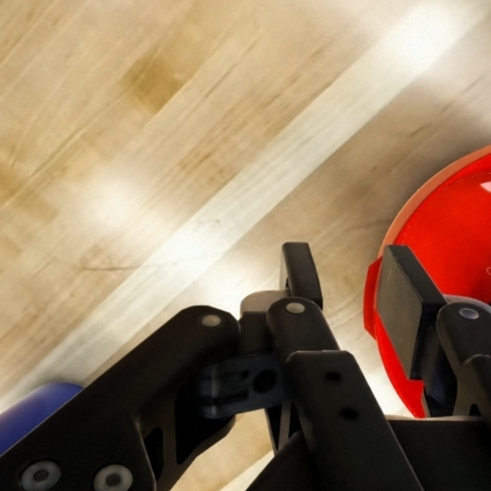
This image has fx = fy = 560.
lens-to-spot at (150,309) distance (cm) = 32
the spot at (48,14) left/right of gripper = left
the spot at (48,14) along-axis offset from the jaw tips (cm) = 17
